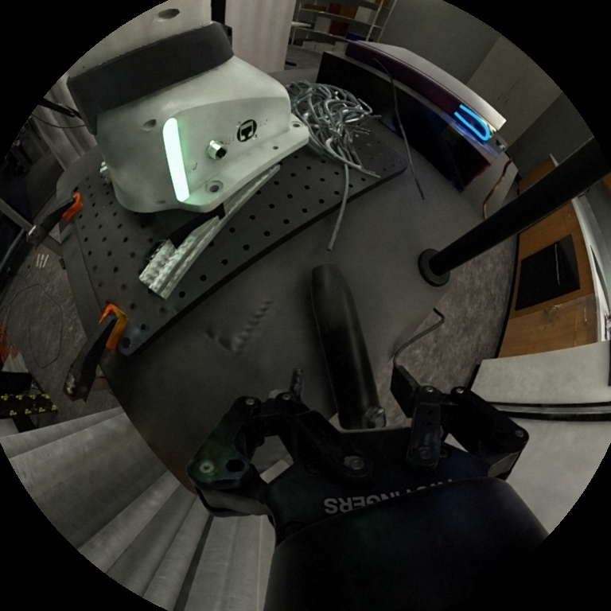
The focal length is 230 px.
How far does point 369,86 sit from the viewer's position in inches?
11.25

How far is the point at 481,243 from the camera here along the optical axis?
0.171 meters

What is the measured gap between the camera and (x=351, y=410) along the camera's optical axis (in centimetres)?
17.4

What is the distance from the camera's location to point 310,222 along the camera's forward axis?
0.240m

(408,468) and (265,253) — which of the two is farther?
(265,253)

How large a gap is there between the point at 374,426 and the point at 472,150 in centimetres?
42.3

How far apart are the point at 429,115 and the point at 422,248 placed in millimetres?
256

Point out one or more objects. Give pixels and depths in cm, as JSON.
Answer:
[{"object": "laptop", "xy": [467, 102], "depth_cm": 22.7}, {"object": "tapered cylinder", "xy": [350, 403], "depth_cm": 17.5}]

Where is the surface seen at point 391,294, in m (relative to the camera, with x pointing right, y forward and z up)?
(0.095, 0.246, 0.012)

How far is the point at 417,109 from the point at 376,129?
9.0 cm

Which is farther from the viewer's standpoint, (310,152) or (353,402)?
(310,152)

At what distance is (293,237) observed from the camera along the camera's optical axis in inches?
9.53

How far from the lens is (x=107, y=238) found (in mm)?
190

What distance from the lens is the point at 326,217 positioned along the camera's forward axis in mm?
256

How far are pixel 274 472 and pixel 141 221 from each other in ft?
2.951

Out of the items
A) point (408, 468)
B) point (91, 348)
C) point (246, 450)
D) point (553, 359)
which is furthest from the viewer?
point (553, 359)

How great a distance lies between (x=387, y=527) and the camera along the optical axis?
25mm

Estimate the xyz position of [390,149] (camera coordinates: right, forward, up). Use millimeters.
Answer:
(136, 294, 249)
